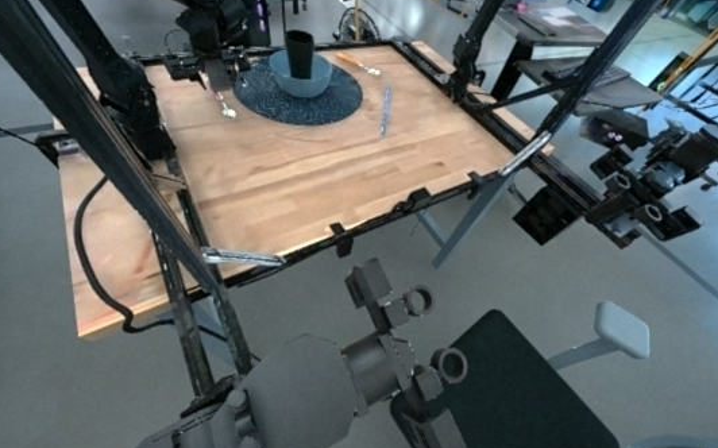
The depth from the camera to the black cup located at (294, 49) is 29 inches.
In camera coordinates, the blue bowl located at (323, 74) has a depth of 34 inches.
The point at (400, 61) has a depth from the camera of 42 inches.
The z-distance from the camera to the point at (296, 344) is 7 inches.
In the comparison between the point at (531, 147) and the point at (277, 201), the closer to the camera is the point at (277, 201).
